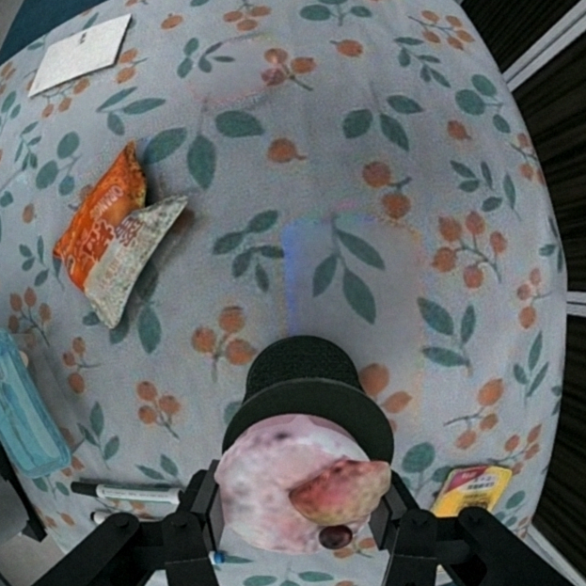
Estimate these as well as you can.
Can you tell me whether the pink round container near <306, 459> or the clear plastic box near <35, 358> is closer to the camera? Tell me briefly.
Answer:
The pink round container, I think.
Depth reading at the black capped marker near <173, 495>? Tell me briefly.
Answer:
Around 0.219 m.
How far apart, point to point, are the white card near <55, 67> and the surface at <455, 80>? Tell me briefly.
Answer:
Approximately 0.460 m.
I'd like the distance from the camera to the surface at <112, 480>. Answer in a sentence.
Answer:
That's 0.233 m.
What is the direct line distance between the black capped marker near <173, 495> and the pink round container near <306, 459>? Answer in a sentence.
Answer:
The distance is about 0.216 m.
What's the distance to the surface at <210, 109> from the camera position? Answer in a sentence.
Answer:
It's roughly 0.215 m from the lens.
Please tell me the depth of the surface at <97, 151> as seen from the camera. Answer in a sentence.
Answer:
It's about 0.217 m away.
